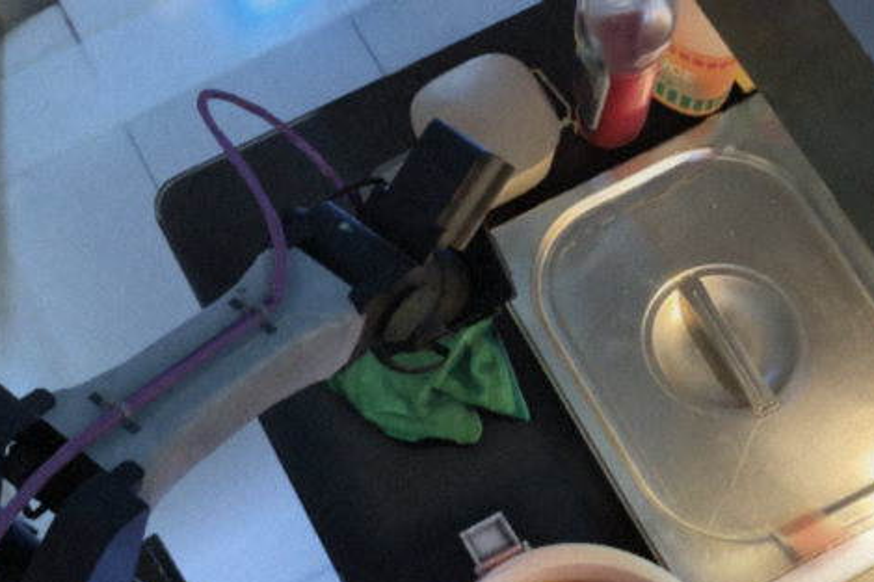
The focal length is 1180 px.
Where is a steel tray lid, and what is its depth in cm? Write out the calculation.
Position in the image: (726, 322)
Endpoints: (626, 160), (849, 537)
Size in the image = sqrt((849 - 626)^2 + (537 - 160)^2) = 438 px
Real size: about 34.0 cm
Distance = focal length * real size / size in the image = 1180 * 34.0 / 438 = 91.6 cm
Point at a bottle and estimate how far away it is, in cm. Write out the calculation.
Position in the image: (609, 73)
Endpoints: (573, 71), (658, 74)
Size in the image = sqrt((658 - 573)^2 + (74 - 71)^2) = 85 px
Real size: about 6.3 cm
Distance = focal length * real size / size in the image = 1180 * 6.3 / 85 = 87.5 cm
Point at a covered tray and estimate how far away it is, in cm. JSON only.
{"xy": [648, 192], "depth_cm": 95.8}
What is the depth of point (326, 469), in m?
0.944
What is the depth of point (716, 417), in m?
0.908
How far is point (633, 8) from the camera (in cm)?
79.6
